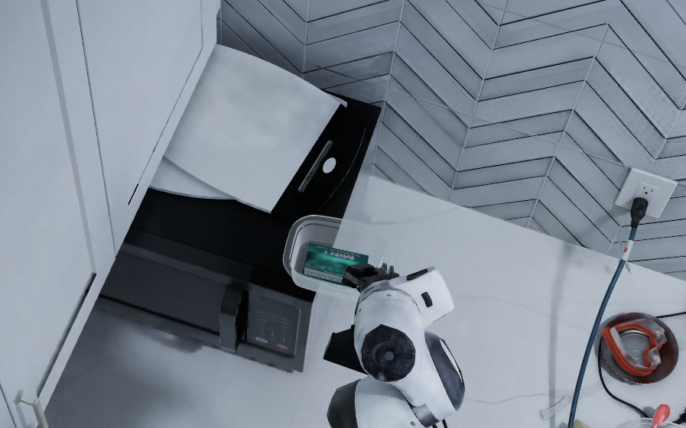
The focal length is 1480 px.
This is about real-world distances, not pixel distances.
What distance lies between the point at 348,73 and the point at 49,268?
750 mm

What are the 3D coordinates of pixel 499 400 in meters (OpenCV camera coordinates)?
(0.269, 0.320, 2.544)

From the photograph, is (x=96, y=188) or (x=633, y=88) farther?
(x=633, y=88)

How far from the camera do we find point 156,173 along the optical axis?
2.316m

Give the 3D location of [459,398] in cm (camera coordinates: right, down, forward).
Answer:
(14.9, 23.7, 190.0)

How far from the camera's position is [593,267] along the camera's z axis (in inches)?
105.38

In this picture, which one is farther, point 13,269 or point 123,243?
point 123,243

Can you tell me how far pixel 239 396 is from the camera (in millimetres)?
2514

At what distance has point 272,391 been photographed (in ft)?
8.274

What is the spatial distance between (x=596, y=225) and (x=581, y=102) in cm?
35.9

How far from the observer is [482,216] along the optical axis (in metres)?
2.710

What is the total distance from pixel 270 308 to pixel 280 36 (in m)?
0.459

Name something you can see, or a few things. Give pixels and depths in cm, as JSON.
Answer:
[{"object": "power cable", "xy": [570, 423], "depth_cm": 246.0}, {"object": "large cutting board", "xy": [181, 182], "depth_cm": 231.3}, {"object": "heart shaped cookie cutter", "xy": [650, 330], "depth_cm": 260.5}, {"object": "socket", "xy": [656, 193], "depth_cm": 245.7}]

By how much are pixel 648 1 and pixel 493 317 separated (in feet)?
2.425

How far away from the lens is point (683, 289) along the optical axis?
2.669 metres

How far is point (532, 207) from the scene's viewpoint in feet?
8.658

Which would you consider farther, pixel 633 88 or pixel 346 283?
pixel 633 88

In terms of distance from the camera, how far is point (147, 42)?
200.0cm
